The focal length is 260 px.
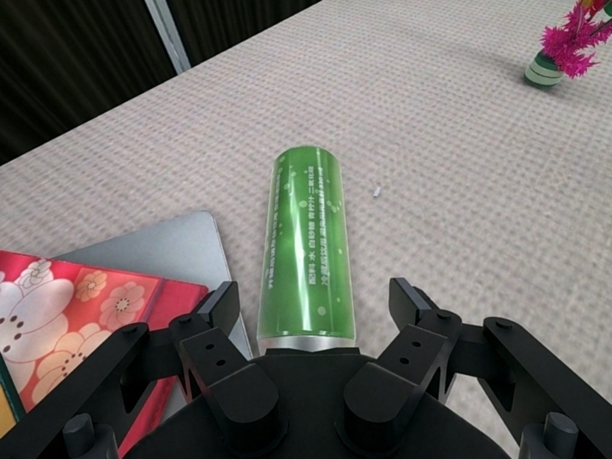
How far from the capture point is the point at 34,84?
1.839 feet

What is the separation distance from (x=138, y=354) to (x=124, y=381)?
0.039 feet

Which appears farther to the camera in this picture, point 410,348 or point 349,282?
point 349,282

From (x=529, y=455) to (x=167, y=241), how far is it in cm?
21.5

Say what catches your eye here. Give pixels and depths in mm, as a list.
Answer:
- green drink can (302,223): 153 mm
- colorful decorative toy (551,63): 287 mm

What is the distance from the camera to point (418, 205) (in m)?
0.23

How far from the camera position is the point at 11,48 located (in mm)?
509

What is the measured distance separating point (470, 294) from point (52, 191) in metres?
0.38

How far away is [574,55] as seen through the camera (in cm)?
27.6

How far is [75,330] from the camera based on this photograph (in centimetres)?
15.6

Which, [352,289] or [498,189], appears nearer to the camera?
[352,289]

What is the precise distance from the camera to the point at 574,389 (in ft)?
0.21

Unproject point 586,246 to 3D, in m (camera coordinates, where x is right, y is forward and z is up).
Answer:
(0.220, 0.203, -0.013)

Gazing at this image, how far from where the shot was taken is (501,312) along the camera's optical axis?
179 mm

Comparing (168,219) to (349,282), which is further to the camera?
(168,219)

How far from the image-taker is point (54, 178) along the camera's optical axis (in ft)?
0.84

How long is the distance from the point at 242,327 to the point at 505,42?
49.8 cm

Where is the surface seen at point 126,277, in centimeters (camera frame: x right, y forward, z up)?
(-12.0, 17.2, -3.2)
